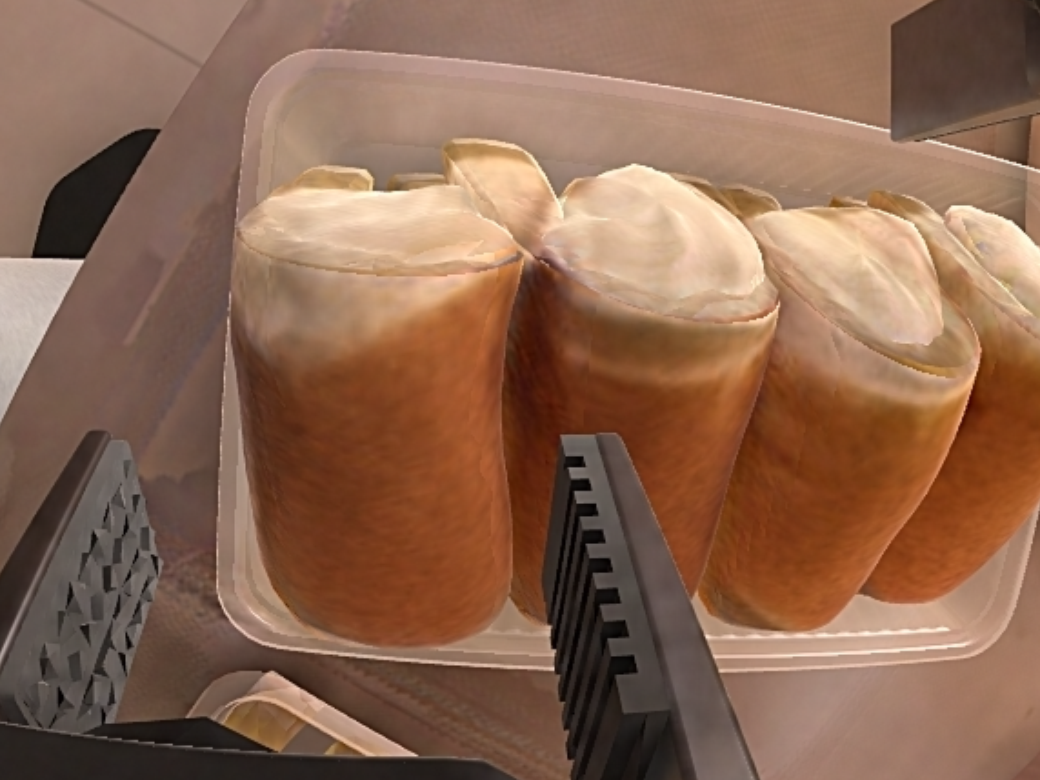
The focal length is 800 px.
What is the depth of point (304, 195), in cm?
15.7
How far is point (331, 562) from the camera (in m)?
0.151
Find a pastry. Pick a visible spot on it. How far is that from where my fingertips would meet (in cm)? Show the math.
Where the fingertips would meet: pixel (350, 513), depth: about 9.7 cm
Pastry: pixel (330, 399), depth: about 12.8 cm
Forward = object depth - fingertip depth = 12.8 - 9.7 = 3.1 cm
Right of the fingertips: about -0.6 cm
Down from the fingertips: about -1.3 cm
Total distance = sqrt(forward^2 + right^2 + down^2) = sqrt(3.1^2 + (-0.6)^2 + (-1.3)^2) = 3.4 cm
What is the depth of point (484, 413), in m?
0.143
